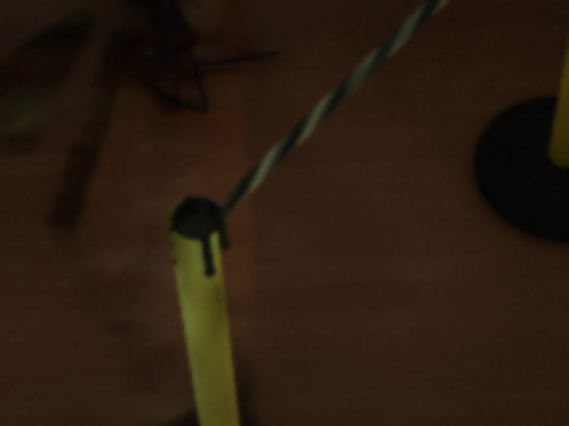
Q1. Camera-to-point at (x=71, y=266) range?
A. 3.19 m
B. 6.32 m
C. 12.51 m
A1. A

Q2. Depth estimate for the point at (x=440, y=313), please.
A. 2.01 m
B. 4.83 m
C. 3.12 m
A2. C

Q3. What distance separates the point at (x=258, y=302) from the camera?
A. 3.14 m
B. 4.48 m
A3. A

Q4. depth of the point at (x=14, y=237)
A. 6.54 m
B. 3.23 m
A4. B

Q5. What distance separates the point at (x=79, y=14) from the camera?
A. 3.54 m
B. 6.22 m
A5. A

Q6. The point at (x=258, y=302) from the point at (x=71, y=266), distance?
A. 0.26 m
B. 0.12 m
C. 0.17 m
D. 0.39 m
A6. D

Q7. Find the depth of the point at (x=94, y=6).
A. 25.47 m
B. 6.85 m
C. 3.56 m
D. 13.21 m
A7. C

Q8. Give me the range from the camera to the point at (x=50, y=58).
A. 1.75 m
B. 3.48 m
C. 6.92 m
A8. B

